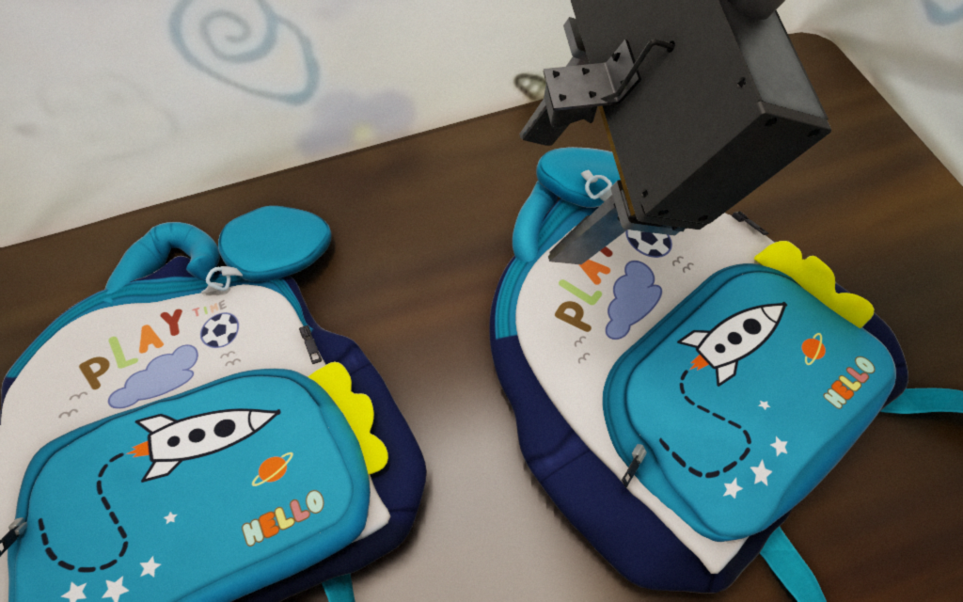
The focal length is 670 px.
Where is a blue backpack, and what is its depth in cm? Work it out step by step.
Position in the image: (643, 426)
Edge pixels: (576, 528), (783, 240)
Span in the image = √((783 − 576)² + (528 − 240)²) = 355 px
True span ≈ 27.0 cm
Distance from the camera = focal length × true span ÷ span in the image = 670 × 27.0 ÷ 355 = 51.0 cm
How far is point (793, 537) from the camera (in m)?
0.488
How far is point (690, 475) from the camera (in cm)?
45.6
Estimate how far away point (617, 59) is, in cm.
35.1
